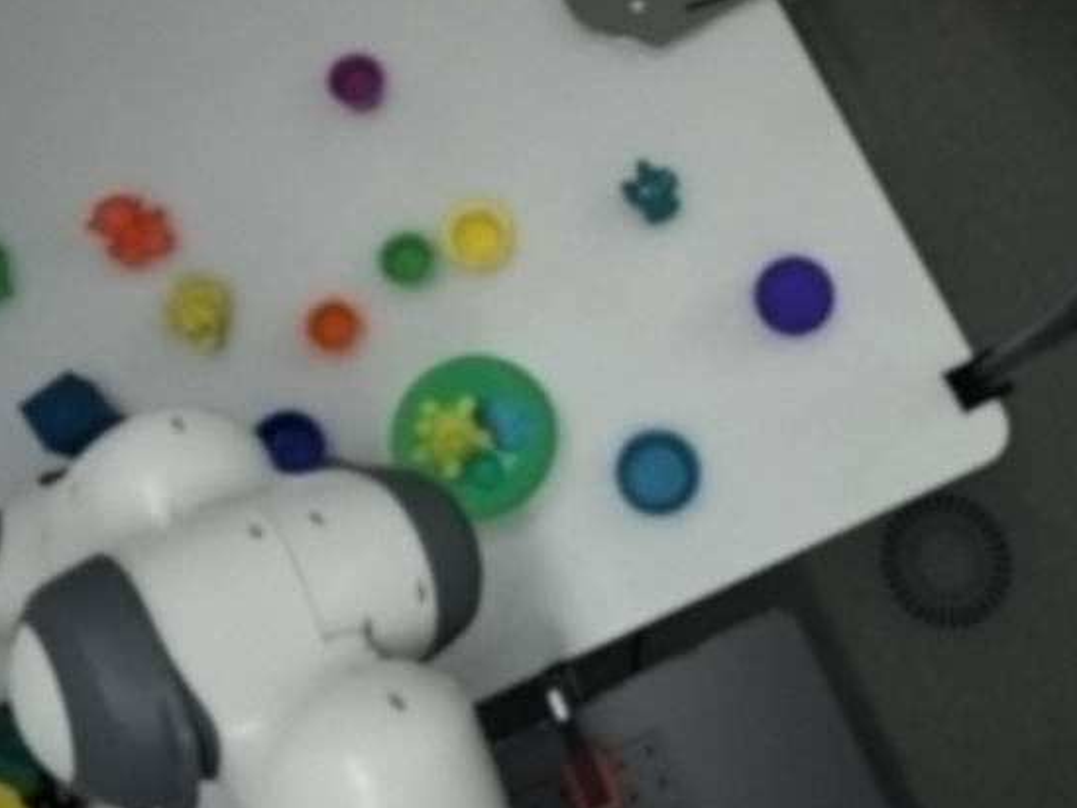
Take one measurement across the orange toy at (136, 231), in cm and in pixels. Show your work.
Physical span ≈ 7.7 cm
Edges: (106, 196), (158, 257)
Span in the image = √((158 - 106)² + (257 - 196)²) = 80 px
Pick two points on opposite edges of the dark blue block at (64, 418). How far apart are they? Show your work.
Physical span ≈ 7.2 cm
Edges: (37, 438), (102, 392)
Span in the image = √((102 - 37)² + (438 - 392)²) = 80 px
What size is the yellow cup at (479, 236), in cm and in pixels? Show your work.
Physical span ≈ 6.5 cm
Edges: (448, 220), (504, 249)
Span in the image = √((504 - 448)² + (249 - 220)²) = 63 px
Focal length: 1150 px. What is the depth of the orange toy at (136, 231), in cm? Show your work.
Depth = focal length × physical span / span in the image = 1150 × 7.7 / 80 = 110.7 cm
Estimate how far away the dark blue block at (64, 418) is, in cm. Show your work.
Depth = focal length × physical span / span in the image = 1150 × 7.2 / 80 = 103.5 cm
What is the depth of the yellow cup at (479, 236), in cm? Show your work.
Depth = focal length × physical span / span in the image = 1150 × 6.5 / 63 = 118.7 cm
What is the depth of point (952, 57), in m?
1.96
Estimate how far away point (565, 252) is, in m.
1.18
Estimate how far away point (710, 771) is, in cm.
93.9
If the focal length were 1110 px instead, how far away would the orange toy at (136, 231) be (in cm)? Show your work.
Depth = focal length × physical span / span in the image = 1110 × 7.7 / 80 = 106.8 cm
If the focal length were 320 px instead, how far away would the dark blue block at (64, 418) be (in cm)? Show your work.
Depth = focal length × physical span / span in the image = 320 × 7.2 / 80 = 28.8 cm
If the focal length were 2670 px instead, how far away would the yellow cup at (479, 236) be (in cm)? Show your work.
Depth = focal length × physical span / span in the image = 2670 × 6.5 / 63 = 275.5 cm
